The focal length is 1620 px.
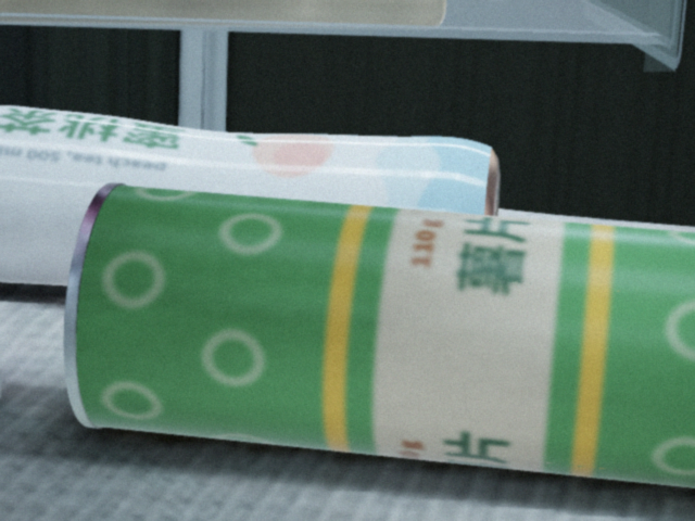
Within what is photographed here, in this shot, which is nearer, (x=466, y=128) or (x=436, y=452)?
(x=436, y=452)

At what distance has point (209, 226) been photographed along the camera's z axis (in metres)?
0.417

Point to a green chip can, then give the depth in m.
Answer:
(186, 328), 0.407 m

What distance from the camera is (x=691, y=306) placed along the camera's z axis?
0.393 m

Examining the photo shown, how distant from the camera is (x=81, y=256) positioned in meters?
0.413

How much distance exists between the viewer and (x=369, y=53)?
133.6 cm

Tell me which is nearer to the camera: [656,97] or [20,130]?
[20,130]

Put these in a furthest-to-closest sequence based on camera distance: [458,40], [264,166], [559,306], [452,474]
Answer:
[458,40] → [264,166] → [452,474] → [559,306]

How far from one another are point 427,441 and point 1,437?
117 millimetres

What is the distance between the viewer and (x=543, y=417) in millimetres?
399

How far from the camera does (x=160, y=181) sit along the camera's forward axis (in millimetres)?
540

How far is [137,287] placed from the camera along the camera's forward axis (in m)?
0.410

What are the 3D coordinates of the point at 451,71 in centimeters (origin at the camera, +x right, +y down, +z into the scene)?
(8.6, -15.7, 135.0)

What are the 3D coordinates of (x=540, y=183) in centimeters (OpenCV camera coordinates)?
(16.5, -6.6, 139.3)

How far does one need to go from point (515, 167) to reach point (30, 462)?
39.21 inches

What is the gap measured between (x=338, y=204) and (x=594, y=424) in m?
0.089

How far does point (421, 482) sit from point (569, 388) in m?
0.050

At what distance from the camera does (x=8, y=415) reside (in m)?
0.454
